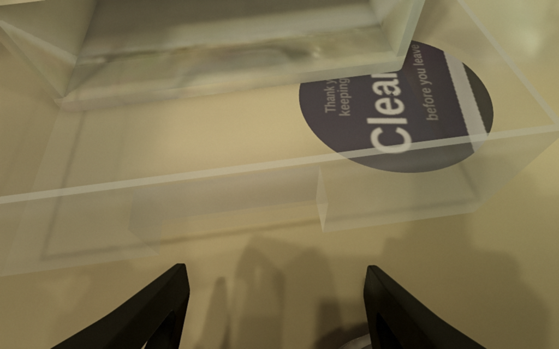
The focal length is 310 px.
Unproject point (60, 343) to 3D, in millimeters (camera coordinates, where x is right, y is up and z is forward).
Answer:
(-44, -34, 62)

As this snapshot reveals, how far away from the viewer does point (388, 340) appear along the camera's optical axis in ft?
0.300

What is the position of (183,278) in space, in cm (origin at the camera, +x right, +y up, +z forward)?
(-3.2, -3.5, 10.3)

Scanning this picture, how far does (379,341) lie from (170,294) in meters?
0.064

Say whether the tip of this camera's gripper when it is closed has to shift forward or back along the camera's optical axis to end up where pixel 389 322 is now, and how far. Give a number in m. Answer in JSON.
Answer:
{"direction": "back", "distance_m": 0.024}

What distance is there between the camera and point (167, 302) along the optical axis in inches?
3.51

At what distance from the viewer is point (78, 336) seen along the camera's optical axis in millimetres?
64

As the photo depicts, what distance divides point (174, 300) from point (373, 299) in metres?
0.062

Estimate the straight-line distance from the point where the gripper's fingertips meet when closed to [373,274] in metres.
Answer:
0.033

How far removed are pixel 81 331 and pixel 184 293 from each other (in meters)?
0.041

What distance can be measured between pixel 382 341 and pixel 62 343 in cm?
8.1

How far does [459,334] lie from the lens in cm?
6.5

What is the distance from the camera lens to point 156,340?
0.092 metres

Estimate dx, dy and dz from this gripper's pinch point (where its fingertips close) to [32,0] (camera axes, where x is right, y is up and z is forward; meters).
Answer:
(-0.114, 0.117, 0.036)

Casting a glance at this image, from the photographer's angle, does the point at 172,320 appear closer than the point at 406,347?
No

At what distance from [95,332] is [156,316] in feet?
0.061

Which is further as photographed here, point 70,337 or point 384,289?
point 384,289

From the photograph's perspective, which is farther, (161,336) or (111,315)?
(161,336)

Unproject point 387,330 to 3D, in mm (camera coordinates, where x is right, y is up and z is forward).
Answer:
(32, -47, 93)

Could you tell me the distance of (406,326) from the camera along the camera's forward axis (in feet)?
0.240

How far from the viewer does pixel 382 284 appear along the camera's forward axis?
8.9cm

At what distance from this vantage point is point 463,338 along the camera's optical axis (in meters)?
0.064

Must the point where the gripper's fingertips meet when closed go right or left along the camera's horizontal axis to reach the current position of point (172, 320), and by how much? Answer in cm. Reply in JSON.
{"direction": "left", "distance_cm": 3.2}

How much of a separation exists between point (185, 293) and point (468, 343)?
0.272ft

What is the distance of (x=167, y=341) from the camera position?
9.1cm
